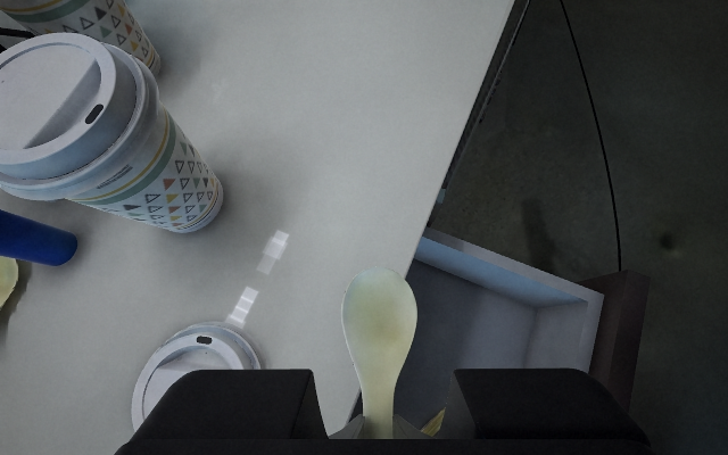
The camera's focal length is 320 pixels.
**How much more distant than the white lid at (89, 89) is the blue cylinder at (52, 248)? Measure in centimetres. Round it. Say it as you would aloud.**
Nine centimetres.

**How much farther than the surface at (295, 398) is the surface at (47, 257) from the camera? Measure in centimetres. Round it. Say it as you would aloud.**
Twenty centimetres.

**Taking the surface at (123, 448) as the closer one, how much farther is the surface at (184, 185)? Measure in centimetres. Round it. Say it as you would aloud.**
Seventeen centimetres.

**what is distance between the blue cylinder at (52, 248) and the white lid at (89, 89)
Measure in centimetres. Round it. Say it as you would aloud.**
Sixteen centimetres.

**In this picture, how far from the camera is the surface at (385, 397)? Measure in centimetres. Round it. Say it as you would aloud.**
Fourteen centimetres.

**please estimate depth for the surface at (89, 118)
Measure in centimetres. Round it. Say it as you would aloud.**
Fifteen centimetres.

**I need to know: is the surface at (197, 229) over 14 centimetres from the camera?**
Yes.

